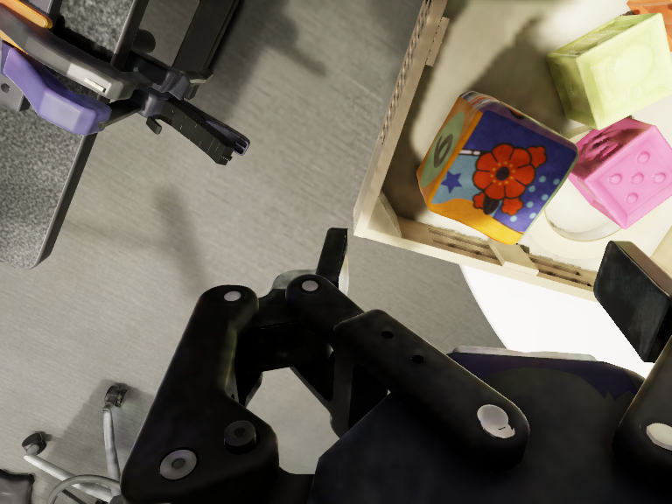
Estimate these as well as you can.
[INFO] lens-to-spot at pixel <381, 70> distance: 1.0 metres
[INFO] more distant of the wheeled furniture located at <82, 481> / the pale yellow block located at <598, 70>: The wheeled furniture
[INFO] the spot at pixel <341, 15> compared to the spot at pixel <297, 438>, nearer: The spot at pixel <341, 15>
[INFO] spatial distance the pale yellow block located at <598, 70> to the wheeled furniture located at <82, 481>: 1.6 metres
[INFO] nearer the camera, the spot at pixel <500, 59> or the spot at pixel <205, 222>: The spot at pixel <500, 59>
